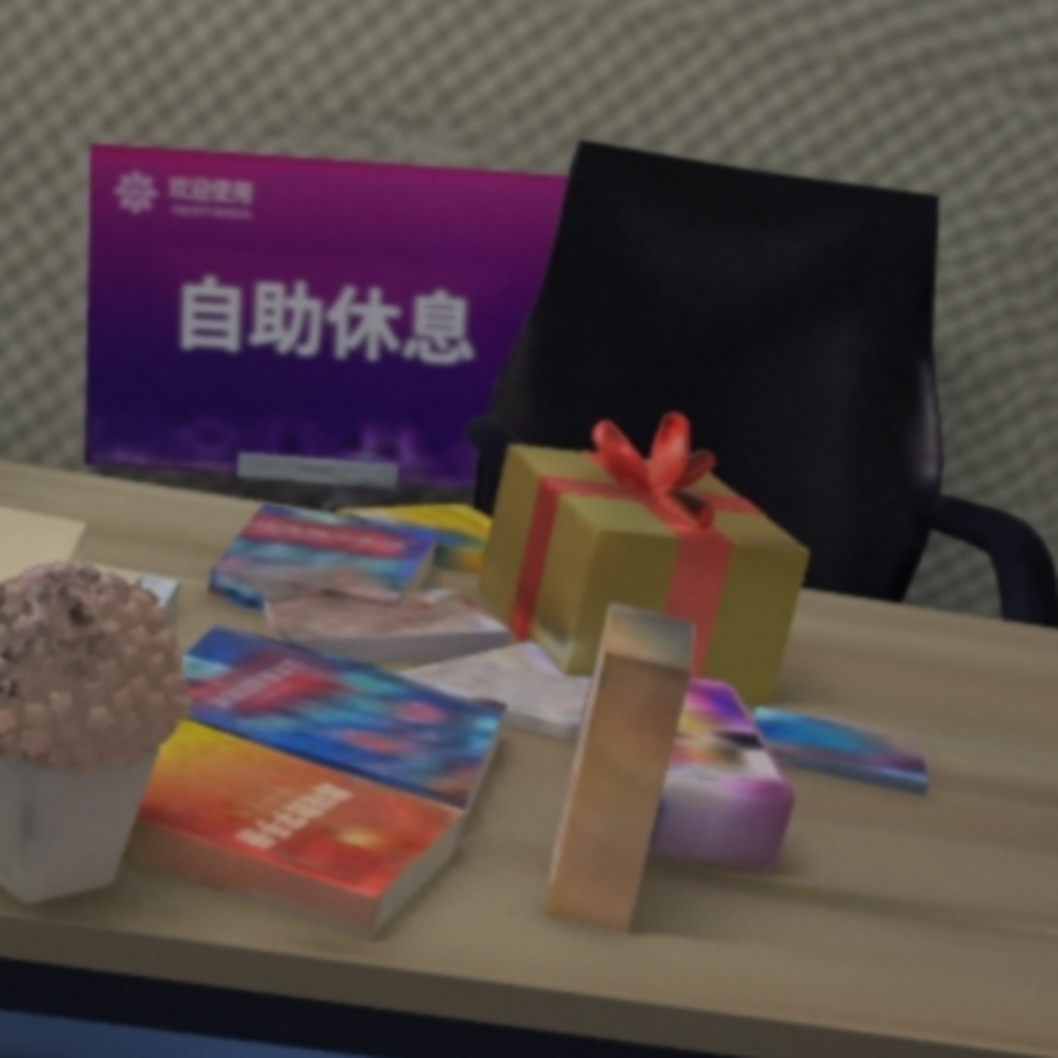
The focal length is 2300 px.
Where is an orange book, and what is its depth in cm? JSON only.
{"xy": [334, 830], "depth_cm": 123.3}
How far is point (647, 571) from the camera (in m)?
1.568
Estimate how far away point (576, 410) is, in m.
2.602
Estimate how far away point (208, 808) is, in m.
1.230
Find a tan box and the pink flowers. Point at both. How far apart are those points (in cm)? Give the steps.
Tan box: pixel (653, 666), depth: about 118.6 cm
Pink flowers: pixel (66, 805), depth: about 112.4 cm
Offset in the image plane: about 30.1 cm
Depth offset = 118.6 - 112.4 = 6.2 cm
Total distance = sqrt(offset in the image plane^2 + depth offset^2) = sqrt(30.1^2 + 6.2^2) = 30.7 cm
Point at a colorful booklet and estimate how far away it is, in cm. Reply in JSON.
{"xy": [383, 557], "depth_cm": 171.3}
